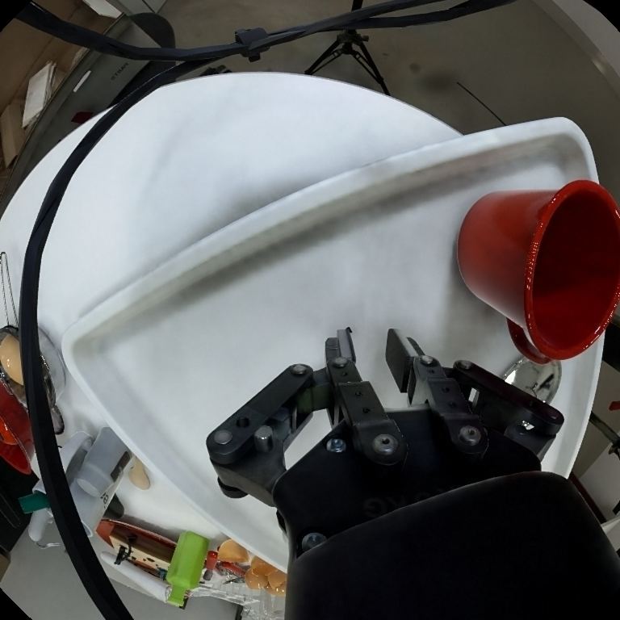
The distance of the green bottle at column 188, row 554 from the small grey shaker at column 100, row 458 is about 21.2 cm.
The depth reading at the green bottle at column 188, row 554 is 27.2 cm.
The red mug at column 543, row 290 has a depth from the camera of 15.5 cm.
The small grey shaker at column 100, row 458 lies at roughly 20.0 cm from the camera.
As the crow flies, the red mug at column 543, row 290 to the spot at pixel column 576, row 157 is 11.0 cm.
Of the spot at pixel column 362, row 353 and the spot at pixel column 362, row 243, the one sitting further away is the spot at pixel column 362, row 353.
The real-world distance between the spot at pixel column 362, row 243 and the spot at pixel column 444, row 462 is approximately 13.3 cm.
